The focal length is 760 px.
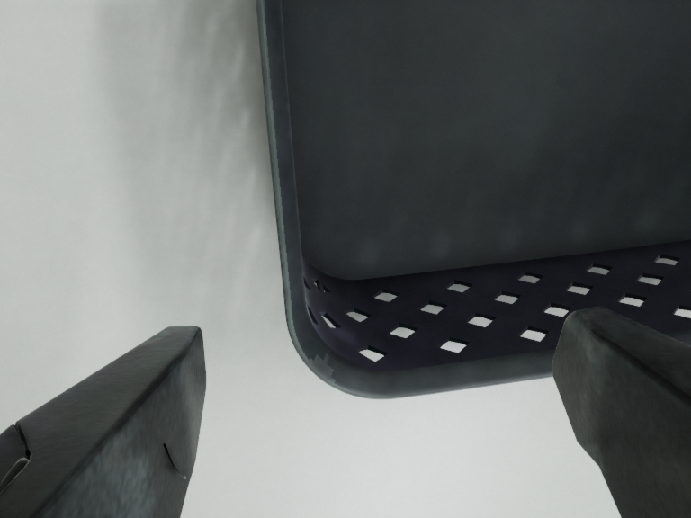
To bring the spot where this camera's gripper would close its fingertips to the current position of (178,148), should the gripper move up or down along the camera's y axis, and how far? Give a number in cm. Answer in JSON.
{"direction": "up", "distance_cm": 4.8}

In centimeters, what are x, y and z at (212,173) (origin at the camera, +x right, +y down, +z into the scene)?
(-4.1, -2.7, 23.4)

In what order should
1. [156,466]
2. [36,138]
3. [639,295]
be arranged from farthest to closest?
[639,295], [36,138], [156,466]

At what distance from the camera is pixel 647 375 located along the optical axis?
84 mm

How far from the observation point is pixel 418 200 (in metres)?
0.246

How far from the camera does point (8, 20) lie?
20.5 cm

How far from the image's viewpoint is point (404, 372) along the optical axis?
20.8 cm

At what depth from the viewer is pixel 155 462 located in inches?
3.30

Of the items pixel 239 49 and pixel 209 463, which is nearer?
pixel 239 49

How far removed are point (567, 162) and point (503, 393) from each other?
93mm

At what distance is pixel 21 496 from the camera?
0.200ft

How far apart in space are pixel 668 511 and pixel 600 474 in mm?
253

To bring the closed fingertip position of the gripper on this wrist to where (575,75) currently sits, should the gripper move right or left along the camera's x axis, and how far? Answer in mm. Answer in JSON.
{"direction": "right", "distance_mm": 66}

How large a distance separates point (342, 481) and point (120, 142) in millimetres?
154

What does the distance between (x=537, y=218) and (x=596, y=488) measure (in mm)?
134

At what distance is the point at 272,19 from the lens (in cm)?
16.1

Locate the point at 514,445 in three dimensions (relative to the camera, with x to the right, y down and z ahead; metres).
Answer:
(0.067, 0.074, 0.302)

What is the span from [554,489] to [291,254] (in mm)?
192

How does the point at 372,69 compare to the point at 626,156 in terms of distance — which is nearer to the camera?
the point at 372,69

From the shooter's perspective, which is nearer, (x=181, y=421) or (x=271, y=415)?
(x=181, y=421)

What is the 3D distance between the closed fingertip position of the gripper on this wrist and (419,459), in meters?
0.198

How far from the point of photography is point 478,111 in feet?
0.779

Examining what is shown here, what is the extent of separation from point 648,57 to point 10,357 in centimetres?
22.7

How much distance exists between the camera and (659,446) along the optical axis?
83 mm

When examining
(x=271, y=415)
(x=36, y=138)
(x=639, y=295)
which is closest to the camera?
(x=36, y=138)

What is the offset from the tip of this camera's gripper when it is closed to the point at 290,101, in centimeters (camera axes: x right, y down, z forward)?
(-2.2, -6.2, 11.5)

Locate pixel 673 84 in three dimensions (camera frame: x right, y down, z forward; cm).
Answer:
(10.6, -5.6, 24.7)
